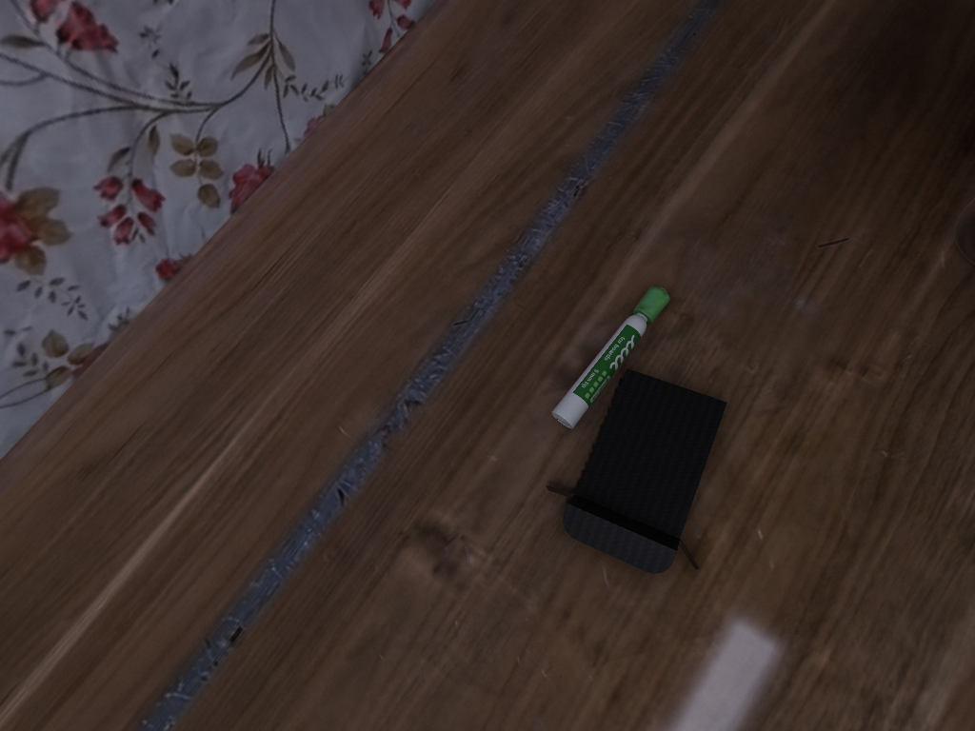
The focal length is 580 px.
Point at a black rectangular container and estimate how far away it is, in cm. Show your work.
Location: (666, 427)
Opposite edges: (613, 556), (671, 383)
Size in pixels = √((671 − 613)² + (556 − 383)²) = 182 px
True size ≈ 11.9 cm
Distance = focal length × true size ÷ size in pixels = 580 × 11.9 ÷ 182 = 37.9 cm
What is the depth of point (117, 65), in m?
0.431
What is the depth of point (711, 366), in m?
0.406
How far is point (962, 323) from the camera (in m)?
0.384
